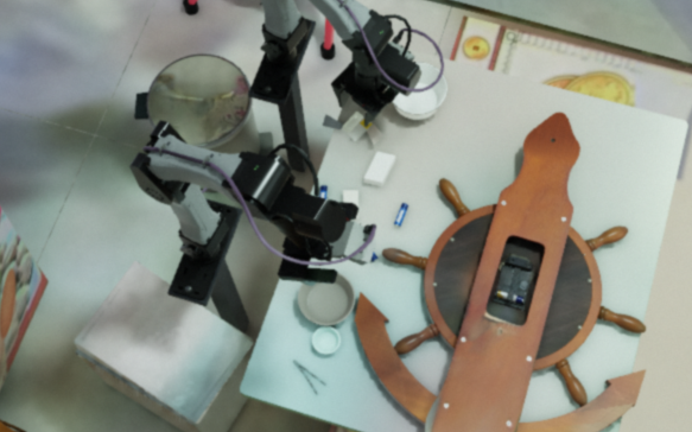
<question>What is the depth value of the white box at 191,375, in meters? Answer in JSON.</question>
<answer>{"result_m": 2.3}</answer>
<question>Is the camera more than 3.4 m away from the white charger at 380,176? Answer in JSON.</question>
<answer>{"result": false}</answer>
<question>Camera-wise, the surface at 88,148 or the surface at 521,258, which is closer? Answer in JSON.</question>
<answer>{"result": "surface at 521,258"}</answer>
